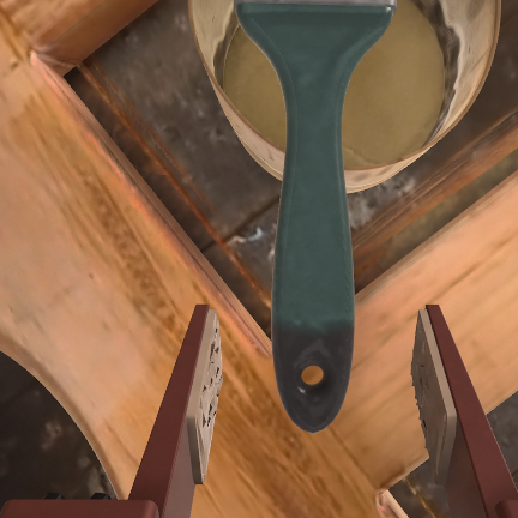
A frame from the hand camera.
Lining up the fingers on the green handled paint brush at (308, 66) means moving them 0.002 m to the left and 0.060 m up.
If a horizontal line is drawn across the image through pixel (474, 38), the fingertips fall below it.
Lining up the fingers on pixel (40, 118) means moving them 0.116 m to the left and 0.019 m up.
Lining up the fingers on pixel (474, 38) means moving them 0.058 m to the right and 0.058 m up.
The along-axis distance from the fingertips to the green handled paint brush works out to 0.052 m.
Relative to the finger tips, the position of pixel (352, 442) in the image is lower.
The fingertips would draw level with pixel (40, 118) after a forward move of 0.128 m.
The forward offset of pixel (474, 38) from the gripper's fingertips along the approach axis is 0.100 m.
